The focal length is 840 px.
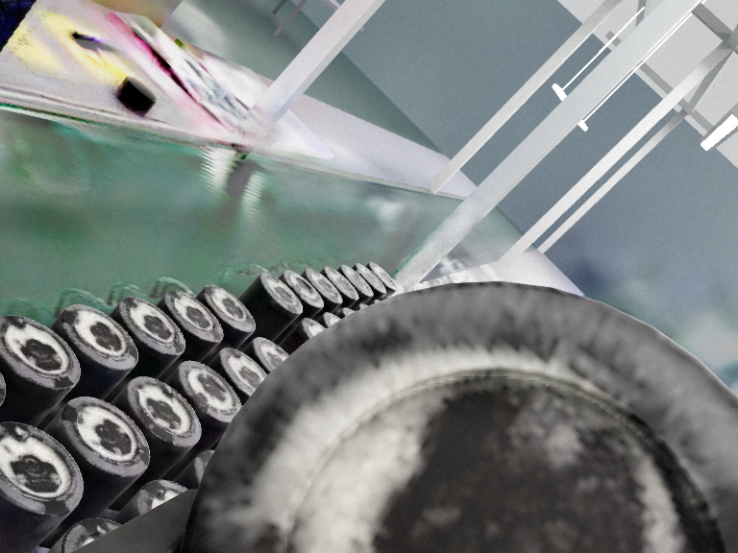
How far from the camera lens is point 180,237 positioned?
112.1 centimetres

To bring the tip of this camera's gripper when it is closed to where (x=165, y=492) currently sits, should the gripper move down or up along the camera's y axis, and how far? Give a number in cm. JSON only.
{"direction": "down", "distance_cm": 9.7}

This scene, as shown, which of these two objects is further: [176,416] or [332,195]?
[332,195]

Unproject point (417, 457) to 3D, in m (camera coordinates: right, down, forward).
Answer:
(0.005, 0.018, 0.084)

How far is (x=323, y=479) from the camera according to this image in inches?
3.28

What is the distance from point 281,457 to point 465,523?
1.9 cm

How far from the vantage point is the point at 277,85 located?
1592 mm

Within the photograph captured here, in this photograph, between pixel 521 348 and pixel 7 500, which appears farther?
pixel 7 500

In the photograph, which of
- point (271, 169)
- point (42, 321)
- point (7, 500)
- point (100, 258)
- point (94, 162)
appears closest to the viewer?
point (7, 500)

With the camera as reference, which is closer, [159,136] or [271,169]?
[159,136]

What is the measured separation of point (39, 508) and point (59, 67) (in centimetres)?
96.0

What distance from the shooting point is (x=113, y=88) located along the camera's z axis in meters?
1.353

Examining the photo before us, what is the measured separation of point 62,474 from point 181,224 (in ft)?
2.415

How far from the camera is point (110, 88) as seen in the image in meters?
1.338

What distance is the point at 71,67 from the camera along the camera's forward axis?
4.171 feet

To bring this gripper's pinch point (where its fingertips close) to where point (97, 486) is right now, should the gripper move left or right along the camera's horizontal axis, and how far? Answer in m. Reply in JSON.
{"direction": "left", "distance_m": 0.166}

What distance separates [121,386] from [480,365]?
1.927 ft

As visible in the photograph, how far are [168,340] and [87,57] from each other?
2.893 feet

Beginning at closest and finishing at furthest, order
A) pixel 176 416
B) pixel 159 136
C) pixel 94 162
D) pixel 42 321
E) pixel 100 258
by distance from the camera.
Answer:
1. pixel 176 416
2. pixel 42 321
3. pixel 100 258
4. pixel 94 162
5. pixel 159 136

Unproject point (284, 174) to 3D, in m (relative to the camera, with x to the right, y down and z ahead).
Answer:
(-0.183, -0.222, 1.823)

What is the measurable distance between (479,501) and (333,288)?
981 mm

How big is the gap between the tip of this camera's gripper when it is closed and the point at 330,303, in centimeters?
91.9

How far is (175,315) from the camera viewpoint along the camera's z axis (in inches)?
26.98

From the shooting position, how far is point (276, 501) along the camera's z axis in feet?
0.265

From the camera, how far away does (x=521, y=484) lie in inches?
3.26

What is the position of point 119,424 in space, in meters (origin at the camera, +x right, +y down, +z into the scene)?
(-0.155, 0.093, 0.523)

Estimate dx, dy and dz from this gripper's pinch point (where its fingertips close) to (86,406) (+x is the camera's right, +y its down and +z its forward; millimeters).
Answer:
(-182, 46, 404)
